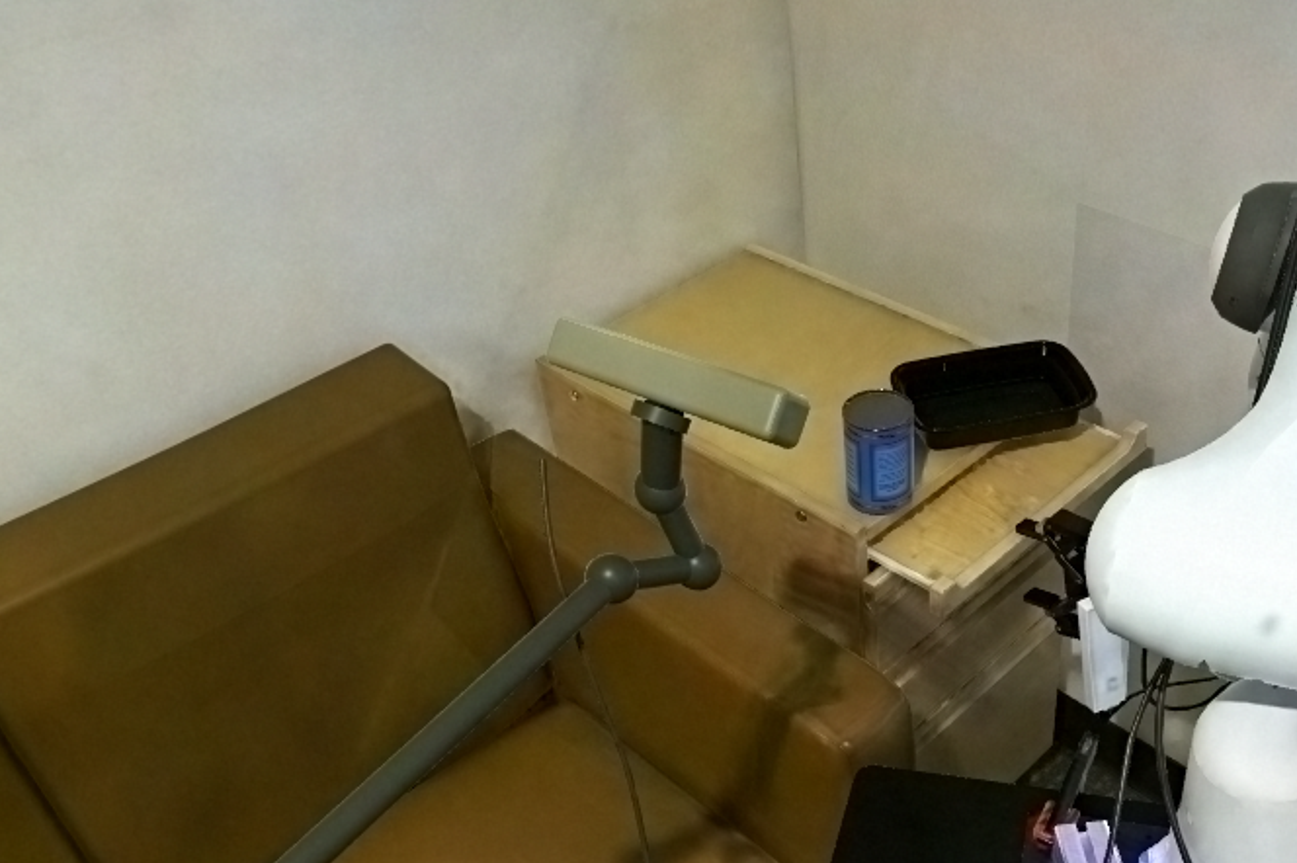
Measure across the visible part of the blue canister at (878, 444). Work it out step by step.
True size ≈ 13.4 cm
Edges: (878, 389), (878, 514)
Apparent size = 514 − 389 = 125 px
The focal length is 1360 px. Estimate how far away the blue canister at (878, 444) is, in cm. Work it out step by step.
Distance from the camera = focal length × true size / apparent size = 1360 × 13.4 / 125 = 145.8 cm
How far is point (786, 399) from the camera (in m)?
0.71
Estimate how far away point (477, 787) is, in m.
1.58
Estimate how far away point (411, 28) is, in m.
1.47
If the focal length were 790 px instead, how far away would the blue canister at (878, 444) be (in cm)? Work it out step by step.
Distance from the camera = focal length × true size / apparent size = 790 × 13.4 / 125 = 84.7 cm
